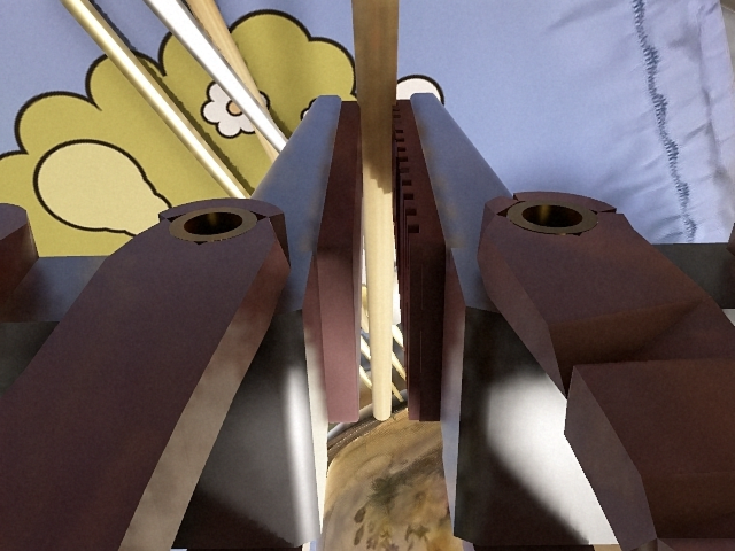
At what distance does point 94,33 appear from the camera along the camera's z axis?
0.514 feet

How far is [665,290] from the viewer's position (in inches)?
1.34

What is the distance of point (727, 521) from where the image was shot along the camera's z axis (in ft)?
0.072

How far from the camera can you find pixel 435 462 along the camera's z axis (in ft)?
0.769

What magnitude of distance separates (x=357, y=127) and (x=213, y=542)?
0.186 feet

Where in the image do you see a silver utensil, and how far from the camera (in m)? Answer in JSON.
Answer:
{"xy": [214, 57], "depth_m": 0.162}

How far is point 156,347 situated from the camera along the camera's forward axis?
1.21 inches

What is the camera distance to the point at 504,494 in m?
0.049

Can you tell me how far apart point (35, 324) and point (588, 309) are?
0.035m

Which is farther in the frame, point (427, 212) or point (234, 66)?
point (234, 66)

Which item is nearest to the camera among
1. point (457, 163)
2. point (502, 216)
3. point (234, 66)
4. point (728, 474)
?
point (728, 474)

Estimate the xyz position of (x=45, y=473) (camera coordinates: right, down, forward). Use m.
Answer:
(-0.012, 0.007, 0.024)

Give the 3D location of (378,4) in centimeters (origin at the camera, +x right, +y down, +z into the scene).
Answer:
(0.1, -3.6, 8.5)

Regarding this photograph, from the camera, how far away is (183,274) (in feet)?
0.122

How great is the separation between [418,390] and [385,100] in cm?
5.2

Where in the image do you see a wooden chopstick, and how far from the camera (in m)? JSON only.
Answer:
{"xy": [215, 24], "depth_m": 0.160}

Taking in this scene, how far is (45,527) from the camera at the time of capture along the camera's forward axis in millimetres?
21

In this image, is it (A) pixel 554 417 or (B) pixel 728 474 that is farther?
(A) pixel 554 417

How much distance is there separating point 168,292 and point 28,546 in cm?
1.7

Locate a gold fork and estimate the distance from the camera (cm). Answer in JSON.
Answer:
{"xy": [114, 44], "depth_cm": 15.9}
